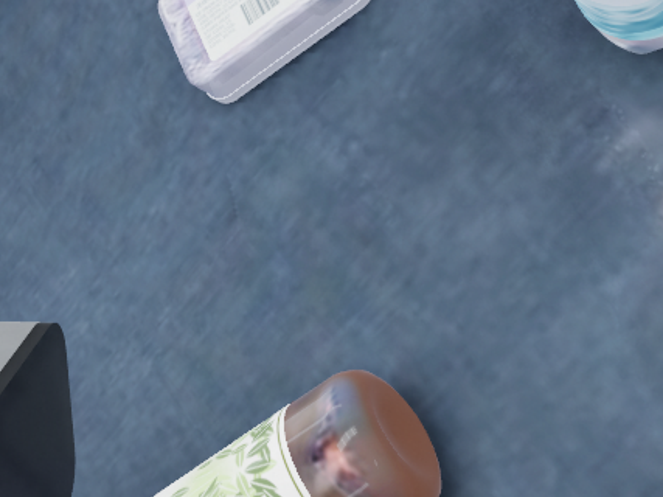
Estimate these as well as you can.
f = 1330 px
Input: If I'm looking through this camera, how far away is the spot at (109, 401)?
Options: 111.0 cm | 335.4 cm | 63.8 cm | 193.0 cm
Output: 63.8 cm
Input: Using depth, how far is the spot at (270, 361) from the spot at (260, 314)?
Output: 2.2 cm.
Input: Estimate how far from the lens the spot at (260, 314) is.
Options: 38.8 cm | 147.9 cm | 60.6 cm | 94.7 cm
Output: 60.6 cm
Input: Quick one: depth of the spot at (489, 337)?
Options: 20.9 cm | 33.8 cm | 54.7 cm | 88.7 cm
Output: 54.7 cm
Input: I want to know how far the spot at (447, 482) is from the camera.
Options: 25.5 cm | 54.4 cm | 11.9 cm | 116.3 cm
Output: 54.4 cm
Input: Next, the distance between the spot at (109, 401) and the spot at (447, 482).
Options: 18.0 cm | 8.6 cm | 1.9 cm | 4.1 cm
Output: 18.0 cm
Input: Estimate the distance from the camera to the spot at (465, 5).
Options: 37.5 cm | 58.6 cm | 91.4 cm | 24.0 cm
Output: 58.6 cm
